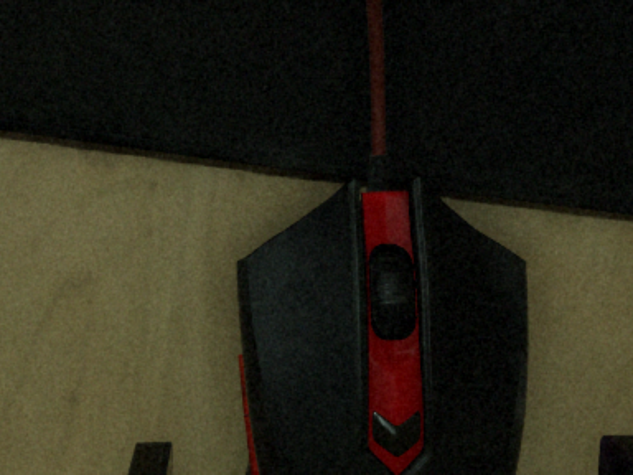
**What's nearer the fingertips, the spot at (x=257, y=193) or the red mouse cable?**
The spot at (x=257, y=193)

